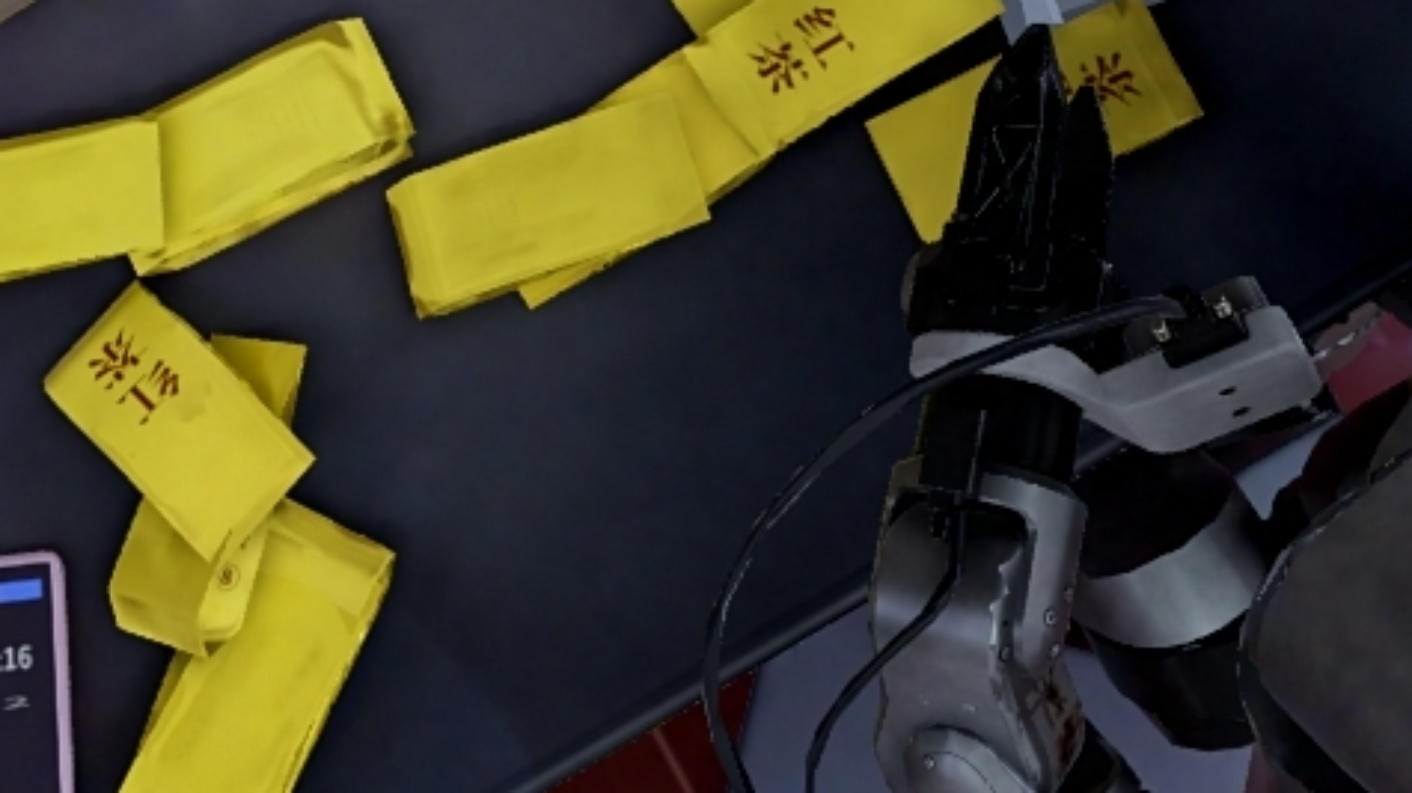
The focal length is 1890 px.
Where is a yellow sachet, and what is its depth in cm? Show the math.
Location: (218, 767)
Edge pixels: (181, 678), (312, 743)
Span in the image = √((312 - 181)² + (743 - 678)²) = 146 px
Actual span ≈ 5.7 cm
Distance = focal length × actual span / span in the image = 1890 × 5.7 / 146 = 73.8 cm
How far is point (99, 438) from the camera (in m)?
0.758
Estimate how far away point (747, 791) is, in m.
0.599
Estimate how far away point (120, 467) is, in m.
0.752
